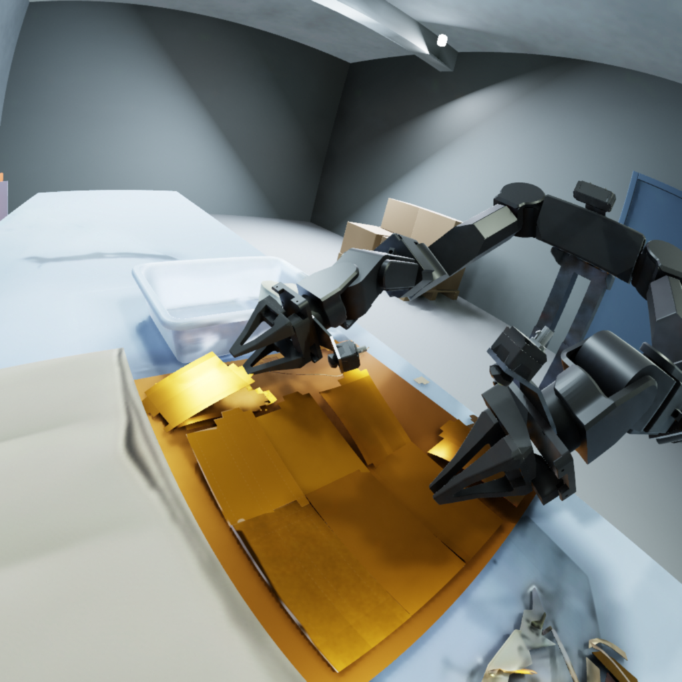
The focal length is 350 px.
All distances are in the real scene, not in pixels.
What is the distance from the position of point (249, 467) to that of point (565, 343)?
85.5 cm

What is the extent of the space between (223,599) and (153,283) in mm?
577

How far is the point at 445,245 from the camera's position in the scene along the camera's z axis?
74.4 cm

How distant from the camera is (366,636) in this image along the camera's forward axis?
0.200 meters

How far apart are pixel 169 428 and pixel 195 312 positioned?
1.069ft

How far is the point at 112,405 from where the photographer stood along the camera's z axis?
0.604 feet

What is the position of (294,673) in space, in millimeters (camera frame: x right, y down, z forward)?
(-17, 124, 86)

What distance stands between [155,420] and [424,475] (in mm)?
316

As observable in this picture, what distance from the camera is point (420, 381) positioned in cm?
58.8

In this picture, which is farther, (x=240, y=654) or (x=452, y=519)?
(x=452, y=519)

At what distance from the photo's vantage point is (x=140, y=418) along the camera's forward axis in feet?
0.601

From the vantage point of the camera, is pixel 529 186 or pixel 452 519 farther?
pixel 529 186

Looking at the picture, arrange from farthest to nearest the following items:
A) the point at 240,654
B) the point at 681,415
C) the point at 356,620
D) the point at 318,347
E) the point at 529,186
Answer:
the point at 529,186 → the point at 318,347 → the point at 681,415 → the point at 356,620 → the point at 240,654

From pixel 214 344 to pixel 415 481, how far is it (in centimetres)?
33.1

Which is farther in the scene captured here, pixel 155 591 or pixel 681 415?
pixel 681 415

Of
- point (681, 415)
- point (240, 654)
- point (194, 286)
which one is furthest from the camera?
point (194, 286)

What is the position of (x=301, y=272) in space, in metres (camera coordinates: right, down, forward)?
(-0.080, -0.139, 0.691)

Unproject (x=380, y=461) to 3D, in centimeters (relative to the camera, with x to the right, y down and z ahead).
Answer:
(4.6, 14.0, 38.3)

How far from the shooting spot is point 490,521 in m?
0.322

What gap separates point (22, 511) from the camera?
0.100m

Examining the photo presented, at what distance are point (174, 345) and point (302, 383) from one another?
191 mm

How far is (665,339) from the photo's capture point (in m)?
0.414

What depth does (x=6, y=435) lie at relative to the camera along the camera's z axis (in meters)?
0.128
